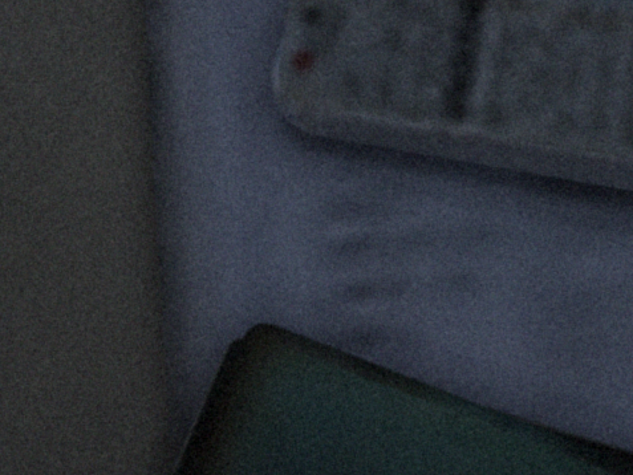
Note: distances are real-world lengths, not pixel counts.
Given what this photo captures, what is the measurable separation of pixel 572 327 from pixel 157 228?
0.113m

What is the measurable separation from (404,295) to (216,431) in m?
0.065

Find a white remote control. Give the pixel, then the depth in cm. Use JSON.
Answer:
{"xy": [599, 114], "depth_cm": 25.3}

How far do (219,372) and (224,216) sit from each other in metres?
0.050

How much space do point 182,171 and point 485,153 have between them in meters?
0.082

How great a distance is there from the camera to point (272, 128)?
28.6 centimetres

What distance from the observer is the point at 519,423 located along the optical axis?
227 millimetres

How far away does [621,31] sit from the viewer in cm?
25.9

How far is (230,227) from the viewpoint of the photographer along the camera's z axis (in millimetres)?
279

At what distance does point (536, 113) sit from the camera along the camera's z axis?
0.255 meters

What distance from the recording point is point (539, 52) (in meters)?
0.260

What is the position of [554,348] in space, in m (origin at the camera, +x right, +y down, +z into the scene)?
(0.062, 0.029, 0.263)

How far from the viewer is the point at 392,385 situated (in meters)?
0.232

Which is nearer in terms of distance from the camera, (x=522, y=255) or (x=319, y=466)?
(x=319, y=466)

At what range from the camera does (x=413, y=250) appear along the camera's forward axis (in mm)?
274

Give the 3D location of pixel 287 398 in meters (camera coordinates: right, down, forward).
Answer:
(-0.007, 0.037, 0.234)

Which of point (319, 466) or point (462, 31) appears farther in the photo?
point (462, 31)
